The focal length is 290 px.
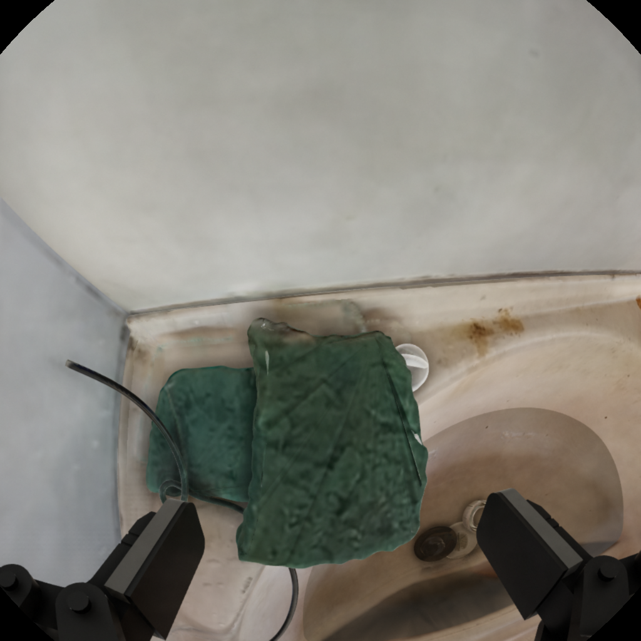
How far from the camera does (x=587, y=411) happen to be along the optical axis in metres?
0.214

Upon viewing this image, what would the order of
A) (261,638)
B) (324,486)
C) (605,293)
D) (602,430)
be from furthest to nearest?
(602,430) → (605,293) → (261,638) → (324,486)

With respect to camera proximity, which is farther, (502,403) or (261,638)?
(502,403)

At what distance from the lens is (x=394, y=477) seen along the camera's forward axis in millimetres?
106

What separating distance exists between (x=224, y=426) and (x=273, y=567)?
0.388 feet

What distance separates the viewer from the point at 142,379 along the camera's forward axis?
15.5 centimetres

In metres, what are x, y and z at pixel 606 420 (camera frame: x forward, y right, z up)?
(0.199, 0.332, -0.116)

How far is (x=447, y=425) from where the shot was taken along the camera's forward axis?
0.801ft

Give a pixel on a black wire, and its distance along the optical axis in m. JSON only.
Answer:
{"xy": [134, 398], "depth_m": 0.102}

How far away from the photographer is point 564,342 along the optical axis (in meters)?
0.164

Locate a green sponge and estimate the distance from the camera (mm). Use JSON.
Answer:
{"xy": [322, 414], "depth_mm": 113}

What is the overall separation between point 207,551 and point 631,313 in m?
0.386

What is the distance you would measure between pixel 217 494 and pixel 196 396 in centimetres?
5.2

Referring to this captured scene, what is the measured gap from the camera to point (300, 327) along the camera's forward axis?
0.164 m

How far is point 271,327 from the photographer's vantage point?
130 mm

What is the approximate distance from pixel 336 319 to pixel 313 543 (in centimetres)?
11.5

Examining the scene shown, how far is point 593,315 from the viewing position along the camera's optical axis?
160mm

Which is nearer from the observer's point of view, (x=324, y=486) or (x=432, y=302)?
(x=324, y=486)

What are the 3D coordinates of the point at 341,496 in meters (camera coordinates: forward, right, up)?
(0.098, 0.008, -0.069)
